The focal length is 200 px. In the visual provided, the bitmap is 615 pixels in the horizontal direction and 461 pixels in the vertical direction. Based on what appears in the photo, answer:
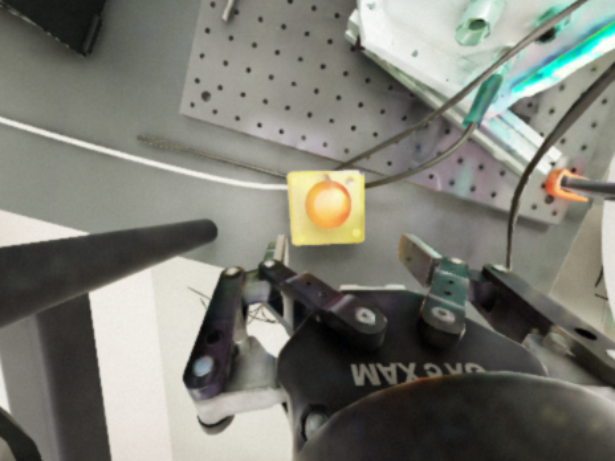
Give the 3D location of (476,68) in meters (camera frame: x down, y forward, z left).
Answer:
(-0.146, 0.187, -0.151)

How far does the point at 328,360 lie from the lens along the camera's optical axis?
62mm

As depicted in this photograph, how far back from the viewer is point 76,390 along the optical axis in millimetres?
95

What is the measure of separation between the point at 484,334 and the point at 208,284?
114.4 cm

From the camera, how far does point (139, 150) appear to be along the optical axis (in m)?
0.232

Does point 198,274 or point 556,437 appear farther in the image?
point 198,274

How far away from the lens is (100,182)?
9.24 inches

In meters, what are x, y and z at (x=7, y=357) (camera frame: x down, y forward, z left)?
(0.054, 0.081, 0.128)

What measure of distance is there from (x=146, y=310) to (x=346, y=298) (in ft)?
4.458

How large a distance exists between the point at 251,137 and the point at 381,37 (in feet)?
0.509

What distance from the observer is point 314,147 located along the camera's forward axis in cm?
22.7

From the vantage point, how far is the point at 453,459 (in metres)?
0.027

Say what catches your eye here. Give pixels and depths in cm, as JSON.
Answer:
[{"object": "stop button", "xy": [312, 213], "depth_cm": 16.1}]

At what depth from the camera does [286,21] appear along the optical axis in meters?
0.210

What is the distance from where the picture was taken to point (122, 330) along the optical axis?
1.044m

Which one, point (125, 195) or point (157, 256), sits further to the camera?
point (125, 195)

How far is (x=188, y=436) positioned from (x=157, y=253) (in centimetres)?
163.5

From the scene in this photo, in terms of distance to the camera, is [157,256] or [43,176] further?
[43,176]
